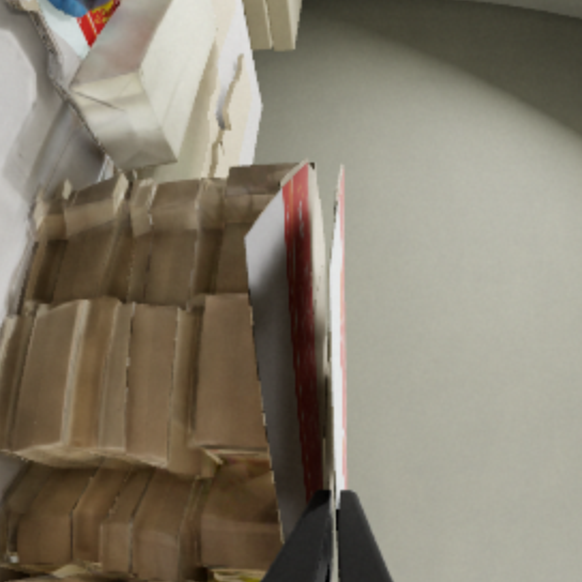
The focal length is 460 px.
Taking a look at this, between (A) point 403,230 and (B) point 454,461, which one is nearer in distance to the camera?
(B) point 454,461

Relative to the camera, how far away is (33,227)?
358 millimetres

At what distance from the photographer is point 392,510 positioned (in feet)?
4.026

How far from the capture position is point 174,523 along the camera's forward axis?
0.277m

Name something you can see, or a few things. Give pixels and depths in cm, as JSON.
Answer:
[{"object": "carton", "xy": [71, 31], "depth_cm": 35.4}, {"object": "white folded cardboard box", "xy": [123, 78], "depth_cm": 36.0}]

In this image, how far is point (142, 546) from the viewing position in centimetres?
26.3

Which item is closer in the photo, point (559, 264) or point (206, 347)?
point (206, 347)

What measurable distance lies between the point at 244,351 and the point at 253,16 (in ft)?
5.964

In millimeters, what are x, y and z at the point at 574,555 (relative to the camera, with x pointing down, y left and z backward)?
(811, -857, -1064)

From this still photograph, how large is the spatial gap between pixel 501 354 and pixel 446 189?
69.0 cm

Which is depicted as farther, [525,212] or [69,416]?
[525,212]

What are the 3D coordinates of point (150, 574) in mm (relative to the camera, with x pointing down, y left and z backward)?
(181, 98, -255)

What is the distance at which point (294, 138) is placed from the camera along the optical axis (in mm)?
1914

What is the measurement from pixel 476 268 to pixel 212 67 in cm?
113.2

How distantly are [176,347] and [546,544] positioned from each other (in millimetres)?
1363

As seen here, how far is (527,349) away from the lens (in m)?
1.385

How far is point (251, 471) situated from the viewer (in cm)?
31.2

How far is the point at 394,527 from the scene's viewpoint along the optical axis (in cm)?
120.3
